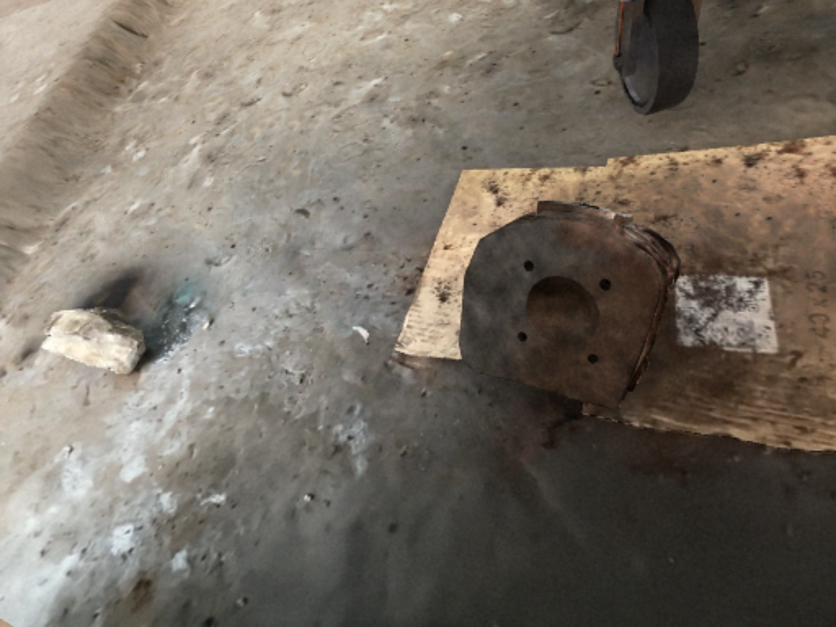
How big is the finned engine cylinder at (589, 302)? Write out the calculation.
True size ≈ 17.3 cm
Opposite edges: (466, 269), (660, 322)
Apparent size = sqrt((660 - 466)^2 + (322 - 269)^2) = 201 px
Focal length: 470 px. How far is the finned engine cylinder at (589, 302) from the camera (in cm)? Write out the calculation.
Distance from the camera = focal length * true size / apparent size = 470 * 17.3 / 201 = 40.5 cm
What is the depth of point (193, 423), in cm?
61.6
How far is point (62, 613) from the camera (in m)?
0.54
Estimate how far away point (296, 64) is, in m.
1.04
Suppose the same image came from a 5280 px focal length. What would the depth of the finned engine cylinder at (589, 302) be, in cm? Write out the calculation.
Distance from the camera = focal length * true size / apparent size = 5280 * 17.3 / 201 = 454.4 cm
